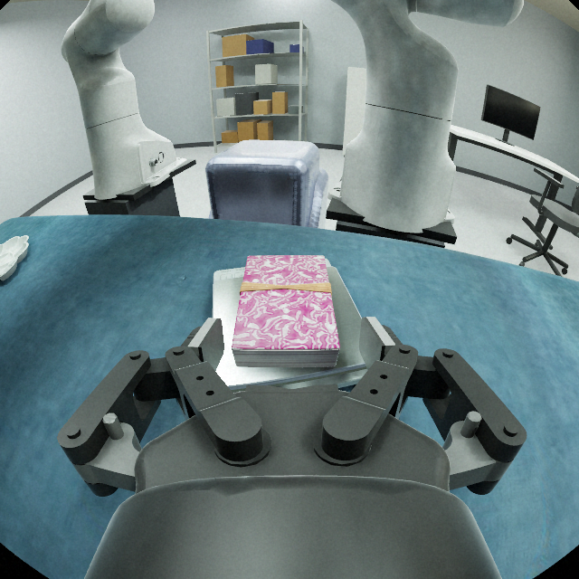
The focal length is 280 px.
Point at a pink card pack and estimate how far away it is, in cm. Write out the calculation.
Location: (273, 327)
Opposite edges: (237, 311), (333, 311)
Apparent size = 333 - 237 = 96 px
Real size ≈ 5.8 cm
Distance from the camera = focal length × real size / apparent size = 280 × 5.8 / 96 = 16.9 cm
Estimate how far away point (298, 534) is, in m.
0.020
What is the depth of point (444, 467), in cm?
5.1
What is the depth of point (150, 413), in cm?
9.6
